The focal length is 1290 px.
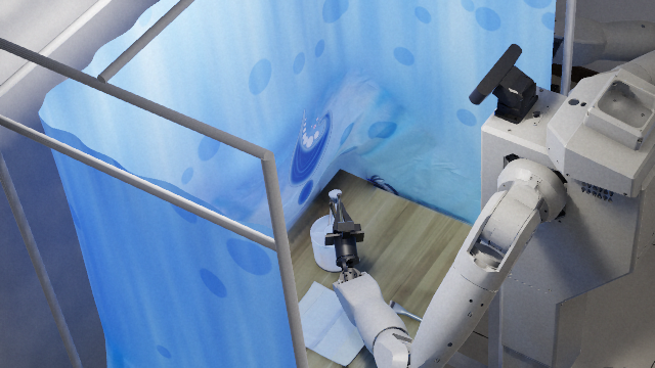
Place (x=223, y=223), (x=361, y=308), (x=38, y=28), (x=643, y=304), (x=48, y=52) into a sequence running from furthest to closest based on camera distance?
(x=643, y=304), (x=361, y=308), (x=38, y=28), (x=48, y=52), (x=223, y=223)

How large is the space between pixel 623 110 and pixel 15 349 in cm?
163.1

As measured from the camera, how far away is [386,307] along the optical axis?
3.10 m

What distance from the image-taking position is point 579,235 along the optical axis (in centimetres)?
286.8

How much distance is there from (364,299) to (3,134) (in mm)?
944

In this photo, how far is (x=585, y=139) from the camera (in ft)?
8.69

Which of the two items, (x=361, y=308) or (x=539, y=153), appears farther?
(x=361, y=308)

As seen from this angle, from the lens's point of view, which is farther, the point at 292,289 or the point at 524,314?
the point at 524,314

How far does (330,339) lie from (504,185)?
30.56 inches

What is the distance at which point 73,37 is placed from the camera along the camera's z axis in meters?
3.03

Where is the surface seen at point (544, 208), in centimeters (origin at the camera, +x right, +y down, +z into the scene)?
(47.0, 5.2, 278.7)

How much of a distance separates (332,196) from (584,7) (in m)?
1.74

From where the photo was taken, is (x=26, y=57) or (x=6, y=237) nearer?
(x=26, y=57)

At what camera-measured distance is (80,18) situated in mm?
2577

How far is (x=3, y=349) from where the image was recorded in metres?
3.23

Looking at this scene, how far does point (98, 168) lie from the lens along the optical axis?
7.508ft

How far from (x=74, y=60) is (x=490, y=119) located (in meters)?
1.00

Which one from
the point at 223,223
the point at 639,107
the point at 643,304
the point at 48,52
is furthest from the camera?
the point at 643,304

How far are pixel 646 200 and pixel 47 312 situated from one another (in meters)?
1.55

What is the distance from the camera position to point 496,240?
274.1 centimetres

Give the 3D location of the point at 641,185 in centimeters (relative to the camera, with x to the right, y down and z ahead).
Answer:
(64.8, 0.3, 266.1)

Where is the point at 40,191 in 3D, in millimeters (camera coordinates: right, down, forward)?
(-697, 19, 3130)

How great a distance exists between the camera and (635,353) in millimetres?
4145
